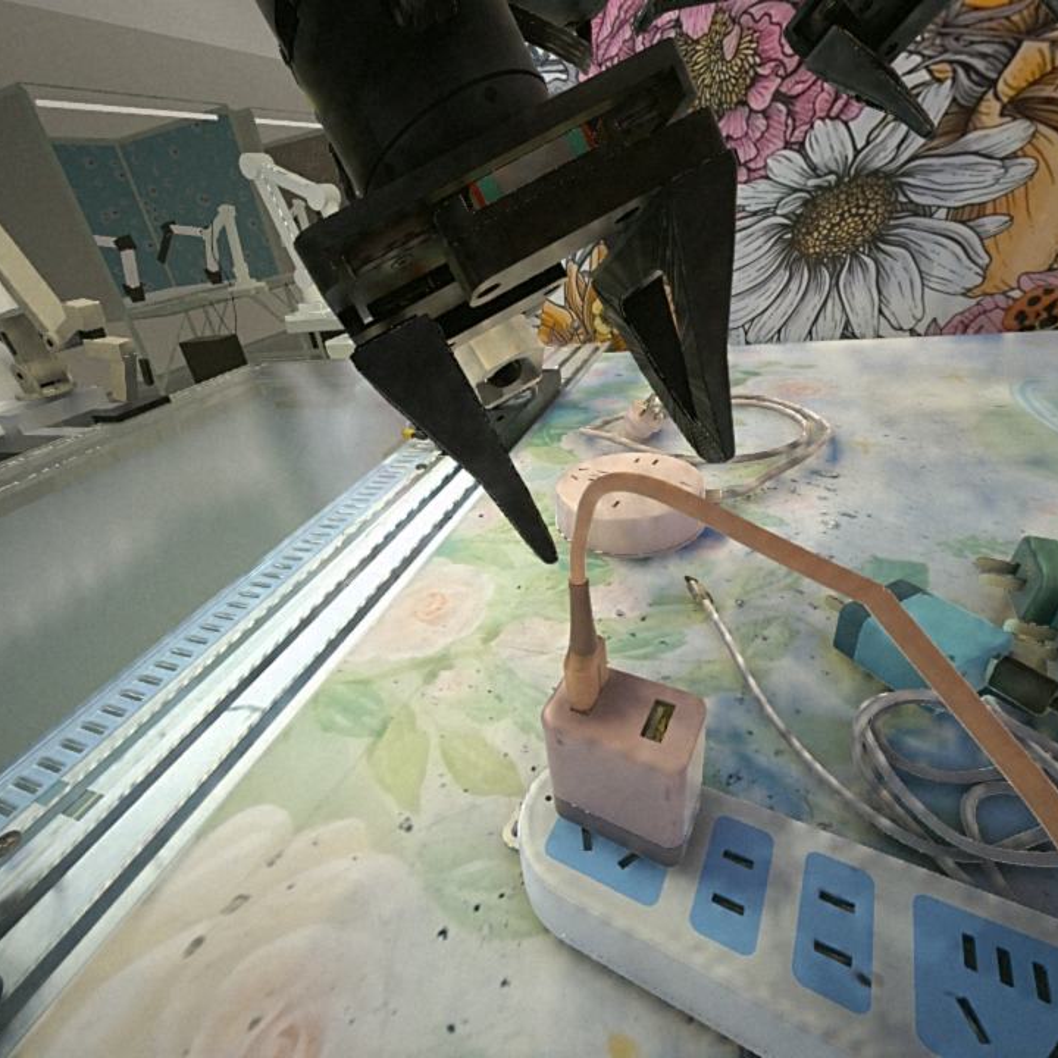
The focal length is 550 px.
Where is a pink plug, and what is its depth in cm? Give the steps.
Location: (625, 772)
Edges: (545, 706), (705, 738)
Size in the image = √((705 - 545)² + (738 - 706)²) = 163 px
True size ≈ 4.2 cm
Depth = focal length · true size / size in the image = 550 · 4.2 / 163 = 14.2 cm
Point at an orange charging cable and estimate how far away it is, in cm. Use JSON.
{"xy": [1045, 800], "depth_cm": 6.7}
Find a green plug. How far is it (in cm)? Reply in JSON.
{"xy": [1055, 573], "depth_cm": 22.9}
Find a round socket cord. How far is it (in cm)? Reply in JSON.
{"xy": [767, 401], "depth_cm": 50.9}
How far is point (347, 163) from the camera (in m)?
0.144
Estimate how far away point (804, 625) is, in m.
0.264
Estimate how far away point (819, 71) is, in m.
0.308
